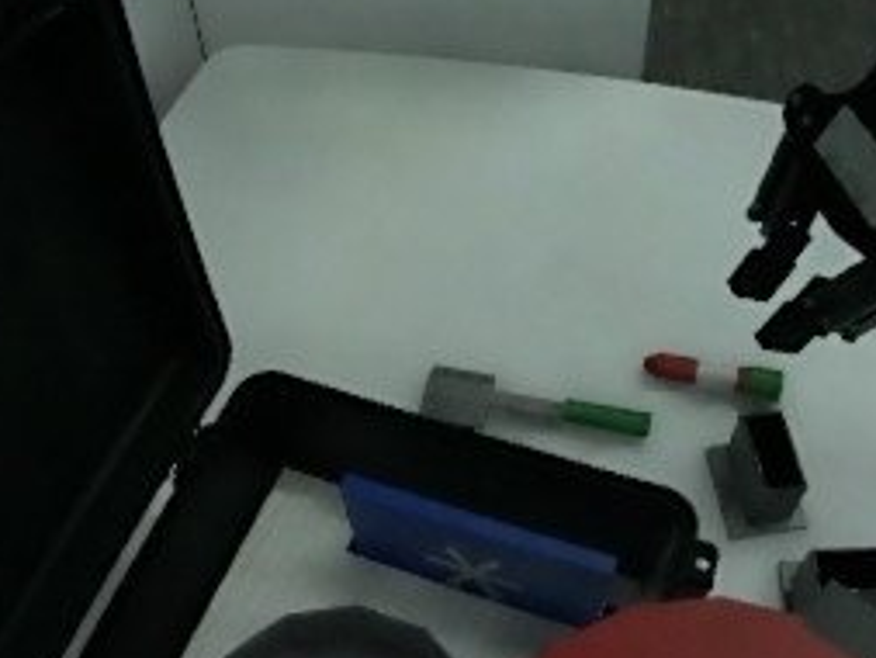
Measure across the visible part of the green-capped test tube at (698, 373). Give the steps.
Actual size ~ 8.3 cm
Endpoints: (644, 364), (782, 387)
Size in the image = sqrt((782 - 644)**2 + (387 - 364)**2) = 140 px
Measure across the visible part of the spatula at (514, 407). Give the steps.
Actual size ~ 12.8 cm
Endpoints: (426, 390), (647, 434)
Size in the image = sqrt((647 - 426)**2 + (434 - 390)**2) = 225 px
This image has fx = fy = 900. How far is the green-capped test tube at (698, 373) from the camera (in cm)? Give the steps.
Distance = focal length * actual size / size in the image = 900 * 8.3 / 140 = 53.4 cm
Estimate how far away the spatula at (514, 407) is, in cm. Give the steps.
Distance = focal length * actual size / size in the image = 900 * 12.8 / 225 = 51.2 cm
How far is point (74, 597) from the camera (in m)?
0.334
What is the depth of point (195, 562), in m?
0.390
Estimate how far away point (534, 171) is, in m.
0.652
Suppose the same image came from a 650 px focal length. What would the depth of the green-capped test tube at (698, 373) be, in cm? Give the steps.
Distance = focal length * actual size / size in the image = 650 * 8.3 / 140 = 38.5 cm
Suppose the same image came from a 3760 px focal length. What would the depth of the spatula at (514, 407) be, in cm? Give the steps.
Distance = focal length * actual size / size in the image = 3760 * 12.8 / 225 = 213.9 cm
